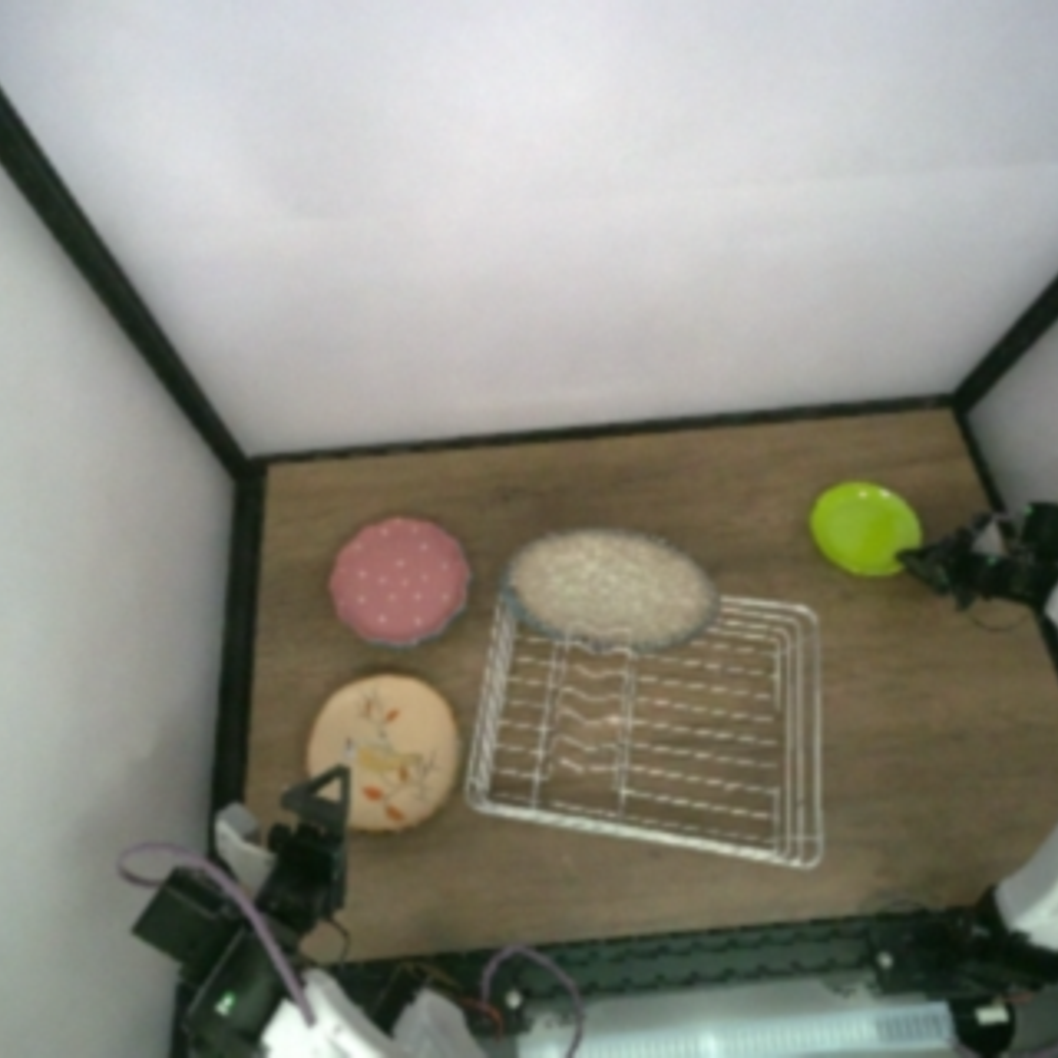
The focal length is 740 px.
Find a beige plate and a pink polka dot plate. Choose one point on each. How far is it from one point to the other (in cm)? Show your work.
Beige plate: at (411, 725), depth ≈ 98.4 cm
Pink polka dot plate: at (398, 573), depth ≈ 107.2 cm
Difference across the image ≈ 20.0 cm
Depth difference = 107.2 − 98.4 = 8.8 cm
Total distance = √(difference across the image² + depth difference²) = √(20.0² + 8.8²) = 21.9 cm
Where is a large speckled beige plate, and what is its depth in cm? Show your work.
Location: (576, 576)
Edge pixels: (500, 590), (717, 590)
Span in pixels = 717 − 500 = 217 px
Actual span ≈ 26.7 cm
Distance = focal length × actual span ÷ span in pixels = 740 × 26.7 ÷ 217 = 91.1 cm
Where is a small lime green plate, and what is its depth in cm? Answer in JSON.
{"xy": [864, 540], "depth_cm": 109.1}
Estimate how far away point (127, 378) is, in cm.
89.8
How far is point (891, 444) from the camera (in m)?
1.17
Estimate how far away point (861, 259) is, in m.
0.94
